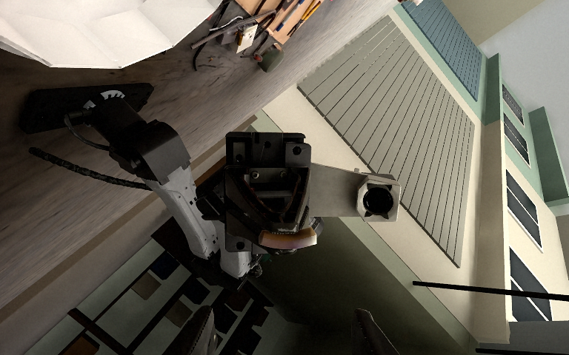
How much reach is still needed along the approach axis to get level with the spot at pixel 209,3? Tell me briefly.
100 millimetres along the approach axis.
In the wrist cam, what up/down offset separates the end effector's pointing axis from the spot at pixel 209,3? Tell me briefly.
111 millimetres up in the tool frame.
gripper cam: up or down to line up with the spot at pixel 155,46? Tell me briefly.
Up, in the image.
how far left-right is the spot at pixel 155,46 relative to the hand
Tell me briefly.
That's 64 millimetres left.
Are my finger tips less than 500 millimetres off from the spot at pixel 196,223? Answer yes or no.
Yes.
Q: lateral offset of the spot at pixel 209,3 from the end effector's fingertips. Tell me briefly.
Approximately 40 millimetres left.
